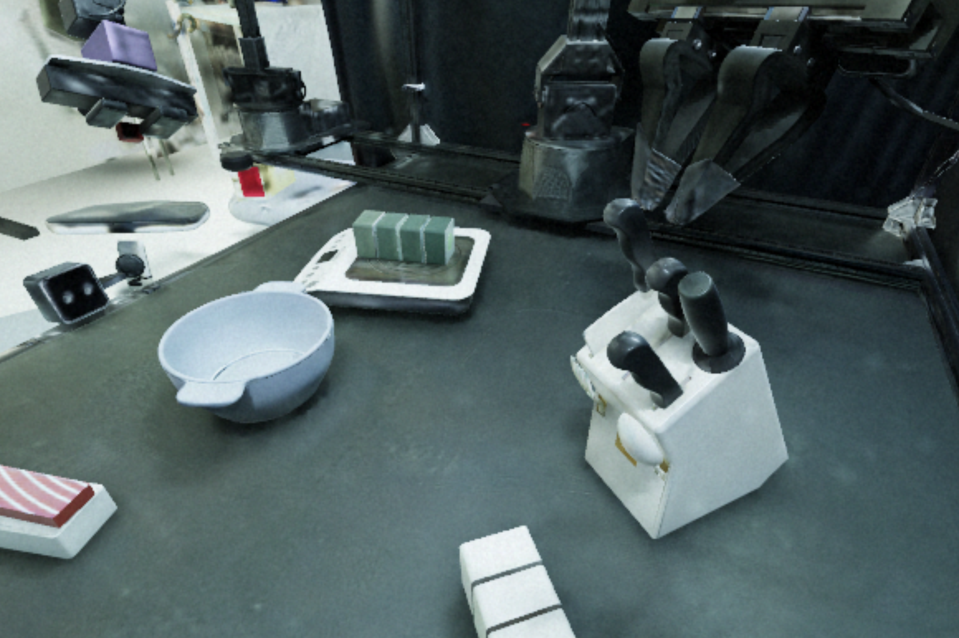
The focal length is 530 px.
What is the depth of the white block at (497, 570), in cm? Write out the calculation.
True size ~ 4.1 cm
Edge pixels: (463, 582), (539, 557)
Size in pixels = sqrt((539 - 463)**2 + (582 - 557)**2) = 80 px
Depth = focal length * true size / size in pixels = 530 * 4.1 / 80 = 27.2 cm
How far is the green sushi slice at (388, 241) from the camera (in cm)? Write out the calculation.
True size ~ 4.6 cm
Edge pixels: (386, 259), (392, 213)
Size in pixels = sqrt((392 - 386)**2 + (259 - 213)**2) = 46 px
Depth = focal length * true size / size in pixels = 530 * 4.6 / 46 = 53.0 cm
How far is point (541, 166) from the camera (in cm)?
66.3
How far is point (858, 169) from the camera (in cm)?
69.7
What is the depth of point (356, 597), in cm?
28.9
